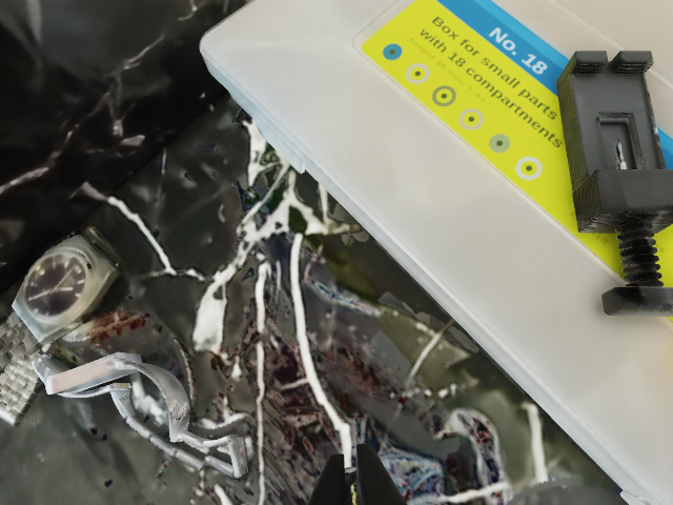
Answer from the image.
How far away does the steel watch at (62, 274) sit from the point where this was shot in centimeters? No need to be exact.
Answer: 23 cm.
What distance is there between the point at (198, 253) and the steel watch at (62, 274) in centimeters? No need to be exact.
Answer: 6 cm.
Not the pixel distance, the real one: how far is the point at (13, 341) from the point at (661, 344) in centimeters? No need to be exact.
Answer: 25 cm.
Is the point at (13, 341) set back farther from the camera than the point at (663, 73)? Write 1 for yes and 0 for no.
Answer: 1
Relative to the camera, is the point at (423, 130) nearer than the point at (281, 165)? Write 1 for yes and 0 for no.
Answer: 1
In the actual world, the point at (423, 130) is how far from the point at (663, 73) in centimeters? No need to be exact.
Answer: 9 cm.
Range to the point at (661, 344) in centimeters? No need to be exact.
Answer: 15 cm.
